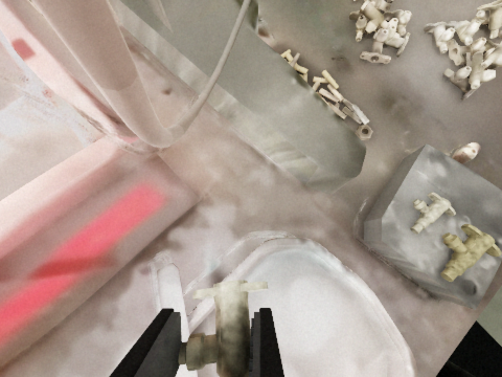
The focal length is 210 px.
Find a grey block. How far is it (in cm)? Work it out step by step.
Pixel: (474, 202)
Opposite edges: (412, 277), (476, 174)
Size in pixels = √((476 − 412)² + (277 − 174)²) = 121 px
Actual size ≈ 14.4 cm
Depth = focal length × actual size / size in pixels = 210 × 14.4 / 121 = 25.0 cm
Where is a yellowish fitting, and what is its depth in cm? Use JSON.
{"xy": [480, 239], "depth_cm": 21.8}
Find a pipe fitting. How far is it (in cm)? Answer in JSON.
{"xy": [360, 25], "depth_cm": 34.2}
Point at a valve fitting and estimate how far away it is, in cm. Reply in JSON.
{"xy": [211, 348], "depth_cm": 7.9}
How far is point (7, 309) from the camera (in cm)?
16.9
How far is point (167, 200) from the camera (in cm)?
22.3
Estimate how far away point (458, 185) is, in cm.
24.7
